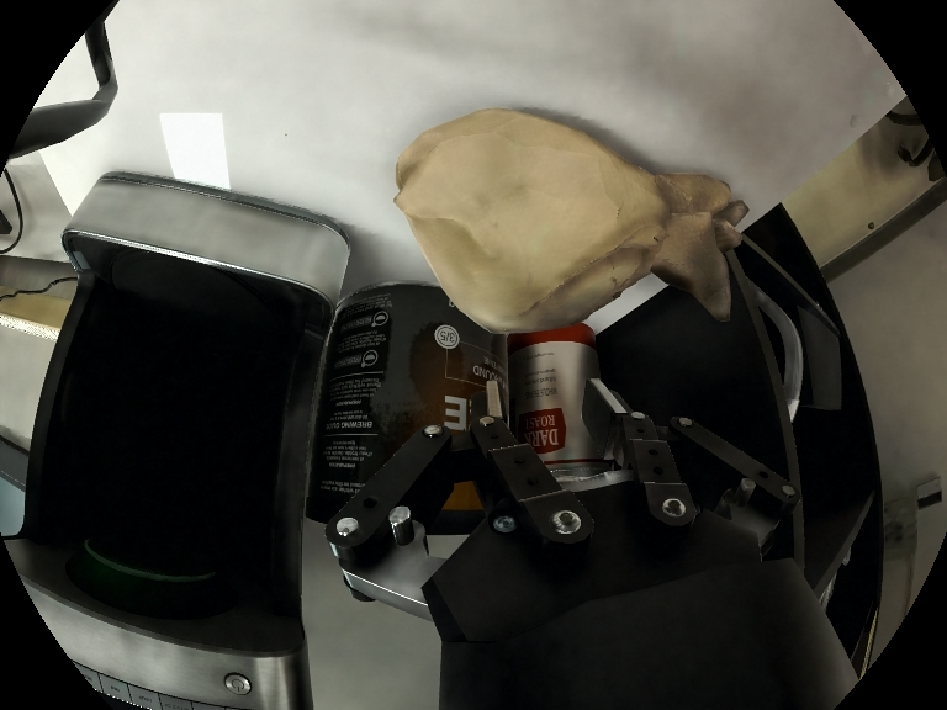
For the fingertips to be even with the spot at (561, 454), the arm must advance 58 millimeters.
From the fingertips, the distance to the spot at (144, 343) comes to 313 millimeters.
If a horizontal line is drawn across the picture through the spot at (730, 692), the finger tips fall above it.
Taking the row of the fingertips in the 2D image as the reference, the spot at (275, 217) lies above it.
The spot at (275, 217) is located 172 millimeters from the end effector's fingertips.
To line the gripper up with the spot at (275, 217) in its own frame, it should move 143 millimeters left and 92 millimeters up.
